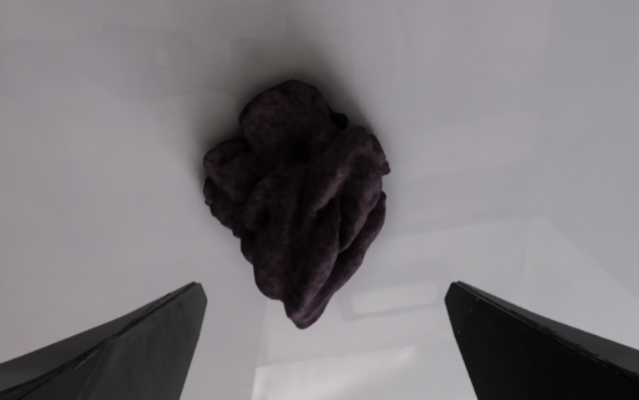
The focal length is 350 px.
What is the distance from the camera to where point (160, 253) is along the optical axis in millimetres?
192

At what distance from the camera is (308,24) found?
14.2cm

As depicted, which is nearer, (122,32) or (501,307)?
(501,307)

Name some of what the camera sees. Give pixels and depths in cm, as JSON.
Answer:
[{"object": "dark brown cloth", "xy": [285, 194], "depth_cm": 14.2}]

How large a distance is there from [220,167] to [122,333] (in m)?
0.094

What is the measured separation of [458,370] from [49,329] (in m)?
0.268

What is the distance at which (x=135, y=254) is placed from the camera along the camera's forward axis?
191mm

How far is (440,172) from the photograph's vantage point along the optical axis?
0.569 ft

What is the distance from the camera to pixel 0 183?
0.559 feet

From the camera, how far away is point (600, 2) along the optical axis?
0.141 m

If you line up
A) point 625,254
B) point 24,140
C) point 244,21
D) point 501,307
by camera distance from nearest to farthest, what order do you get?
point 501,307, point 244,21, point 24,140, point 625,254

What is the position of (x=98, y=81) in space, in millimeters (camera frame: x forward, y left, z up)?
(150, 95, 51)

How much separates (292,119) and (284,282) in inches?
2.70

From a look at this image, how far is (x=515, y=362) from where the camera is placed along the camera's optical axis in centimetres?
8.4

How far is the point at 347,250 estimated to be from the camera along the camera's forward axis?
156 mm

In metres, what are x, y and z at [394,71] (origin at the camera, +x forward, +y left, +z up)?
(0.151, -0.033, 0.056)

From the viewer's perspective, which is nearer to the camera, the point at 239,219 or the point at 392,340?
the point at 239,219

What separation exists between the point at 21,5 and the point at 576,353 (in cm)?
20.8
